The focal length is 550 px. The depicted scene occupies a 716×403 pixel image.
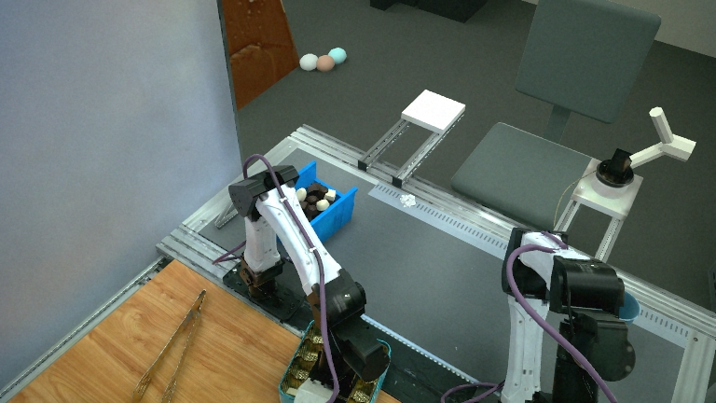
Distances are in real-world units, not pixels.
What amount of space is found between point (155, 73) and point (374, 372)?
0.755 metres

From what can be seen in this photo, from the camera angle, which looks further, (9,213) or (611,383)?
(611,383)

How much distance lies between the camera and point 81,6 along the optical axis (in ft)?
3.115

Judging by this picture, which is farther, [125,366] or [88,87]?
[125,366]

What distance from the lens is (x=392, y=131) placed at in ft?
5.561

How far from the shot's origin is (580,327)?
694mm

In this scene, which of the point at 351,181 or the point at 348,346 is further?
the point at 351,181

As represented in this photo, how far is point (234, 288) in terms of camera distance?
4.225 feet

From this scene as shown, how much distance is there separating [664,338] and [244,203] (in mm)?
987

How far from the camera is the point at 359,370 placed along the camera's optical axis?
86.9cm

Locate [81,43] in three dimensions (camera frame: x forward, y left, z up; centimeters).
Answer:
(97.9, 49.3, 28.2)

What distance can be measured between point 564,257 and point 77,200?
931 mm

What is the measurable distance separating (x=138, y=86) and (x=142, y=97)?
0.028 metres

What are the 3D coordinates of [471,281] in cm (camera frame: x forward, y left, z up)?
(133.7, -27.6, -19.4)

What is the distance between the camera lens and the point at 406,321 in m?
1.251

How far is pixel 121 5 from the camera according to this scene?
1.015 meters

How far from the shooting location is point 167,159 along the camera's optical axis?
4.237 feet
